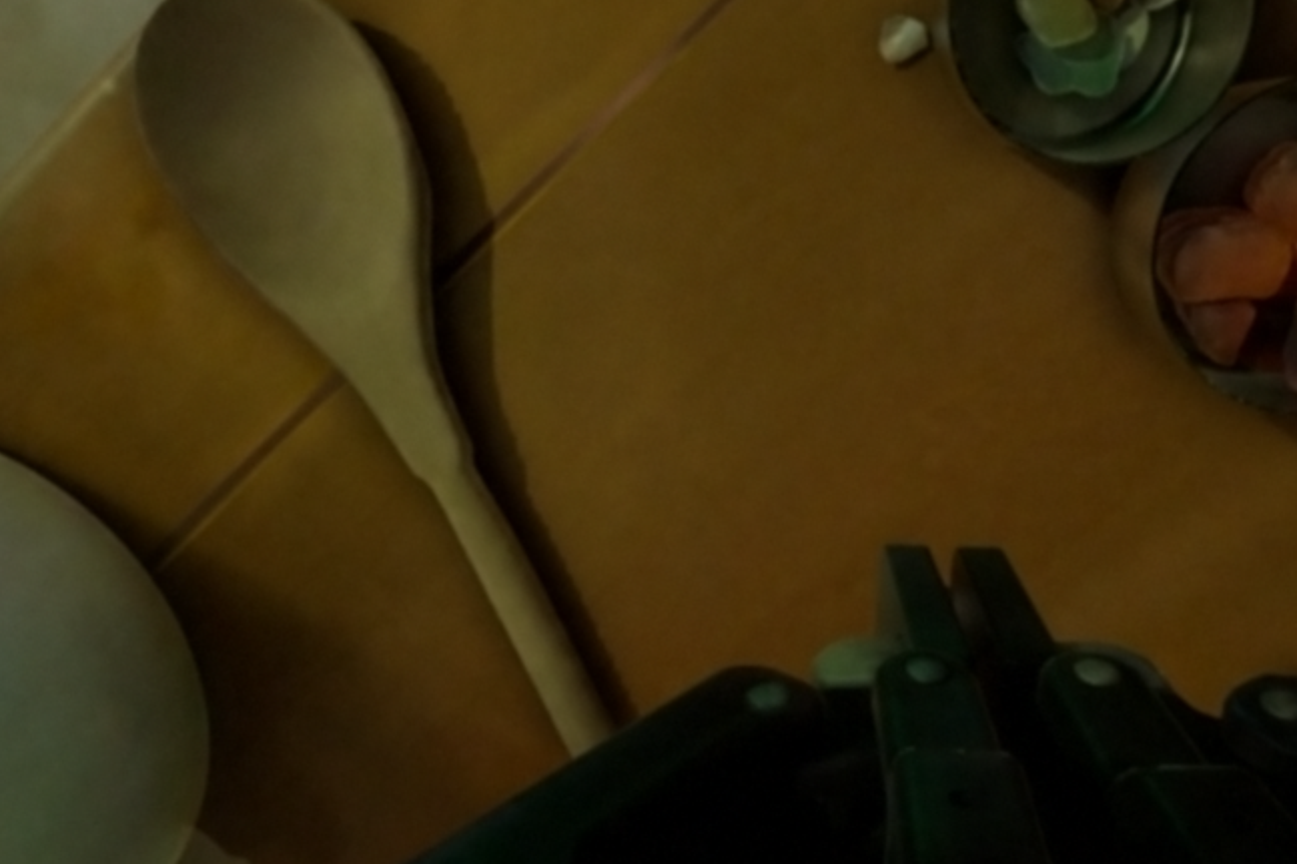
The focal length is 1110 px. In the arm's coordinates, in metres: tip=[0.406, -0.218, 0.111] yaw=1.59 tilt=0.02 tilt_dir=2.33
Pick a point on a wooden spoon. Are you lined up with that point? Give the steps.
Wooden spoon: at (341, 235)
Spot straight below the gripper: (854, 414)
Gap right in the image: about -0.119 m
Gap up in the image: about 0.043 m
Image right, in the arm's axes = (cos(yaw), sin(yaw)) = (cos(1.59), sin(1.59)) = (-0.019, 1.000)
Image up, in the arm's axes = (-sin(yaw), cos(yaw)) = (-1.000, -0.019)
Move = gap right * image right + gap up * image up = -0.119 * (-0.019, 1.000) + 0.043 * (-1.000, -0.019) = (-0.041, -0.120) m
New position = tip + move = (0.406, -0.218) + (-0.041, -0.120) = (0.365, -0.338) m
Distance to move = sqrt((-0.041)^2 + (-0.120)^2) = 0.127 m
Lined up (within 0.02 m)? 0.127 >= 0.02, so no
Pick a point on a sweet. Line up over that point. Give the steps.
Sweet: at (1239, 263)
Spot straight below the gripper: (854, 414)
Gap right in the image: about 0.077 m
Gap up in the image: about 0.043 m
Image right, in the arm's axes = (cos(yaw), sin(yaw)) = (cos(1.59), sin(1.59)) = (-0.019, 1.000)
Image up, in the arm's axes = (-sin(yaw), cos(yaw)) = (-1.000, -0.019)
Move = gap right * image right + gap up * image up = 0.077 * (-0.019, 1.000) + 0.043 * (-1.000, -0.019) = (-0.044, 0.076) m
New position = tip + move = (0.406, -0.218) + (-0.044, 0.076) = (0.362, -0.142) m
Distance to move = sqrt((-0.044)^2 + 0.076^2) = 0.088 m
Already lined up (within 0.02 m)? 0.088 >= 0.02, so no
